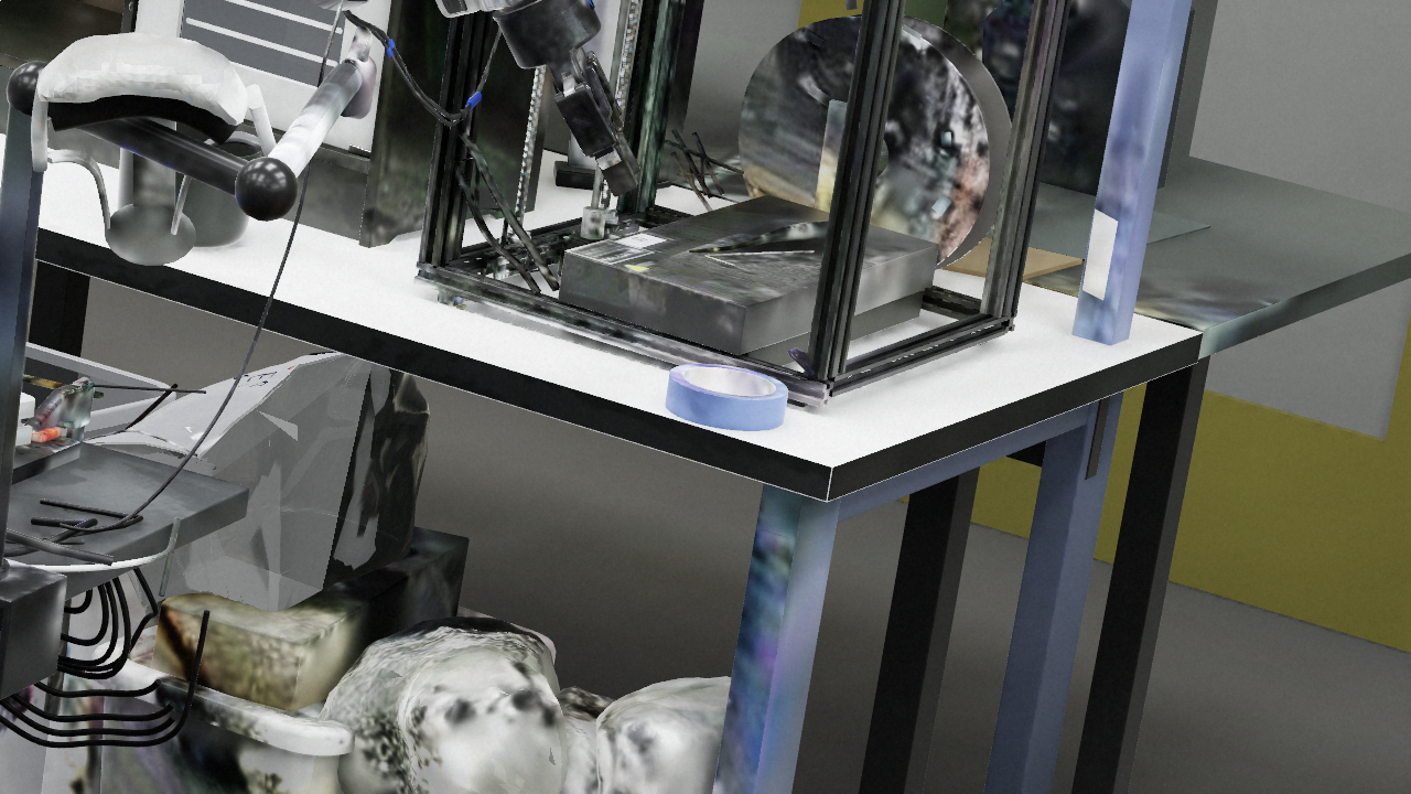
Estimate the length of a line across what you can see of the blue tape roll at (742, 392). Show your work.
Physical size ≈ 10.0 cm
Opposite edges: (666, 389), (785, 406)
Size in the image = √((785 − 666)² + (406 − 389)²) = 120 px
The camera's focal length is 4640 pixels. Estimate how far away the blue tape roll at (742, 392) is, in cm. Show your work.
Distance = focal length × physical size ÷ size in the image = 4640 × 10.0 ÷ 120 = 386.7 cm
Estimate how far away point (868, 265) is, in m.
4.158
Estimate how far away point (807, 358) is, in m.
3.923
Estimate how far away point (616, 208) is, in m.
4.393
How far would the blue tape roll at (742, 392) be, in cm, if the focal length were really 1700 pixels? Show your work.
Distance = focal length × physical size ÷ size in the image = 1700 × 10.0 ÷ 120 = 141.7 cm
